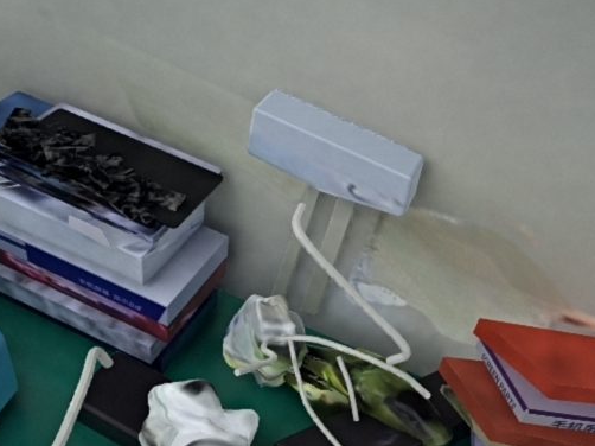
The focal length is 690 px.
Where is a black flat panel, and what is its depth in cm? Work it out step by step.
Position in the image: (129, 174)
Edges: (3, 125), (197, 206)
Size in pixels = sqrt((197 - 3)**2 + (206 - 125)**2) = 210 px
Real size ~ 15.9 cm
Depth = focal length * real size / size in pixels = 690 * 15.9 / 210 = 52.2 cm
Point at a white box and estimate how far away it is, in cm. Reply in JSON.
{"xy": [38, 212], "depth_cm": 52.5}
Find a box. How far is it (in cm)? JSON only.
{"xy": [162, 308], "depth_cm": 52.4}
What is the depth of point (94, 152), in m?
0.543
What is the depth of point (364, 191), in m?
0.483
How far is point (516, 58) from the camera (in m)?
0.425
